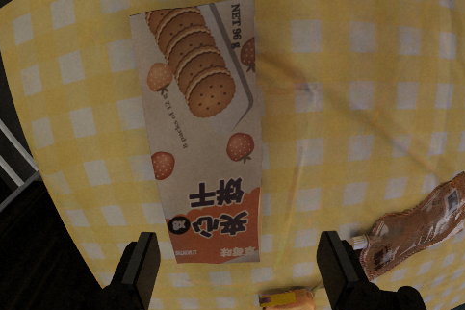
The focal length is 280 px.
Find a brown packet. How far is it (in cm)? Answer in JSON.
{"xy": [448, 201], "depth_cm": 27.3}
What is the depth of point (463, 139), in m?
0.25
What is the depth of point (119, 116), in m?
0.24
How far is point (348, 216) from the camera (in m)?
0.29
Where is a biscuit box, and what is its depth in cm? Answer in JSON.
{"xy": [212, 96], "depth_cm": 18.2}
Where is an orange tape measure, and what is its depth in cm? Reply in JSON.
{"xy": [293, 309], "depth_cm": 31.3}
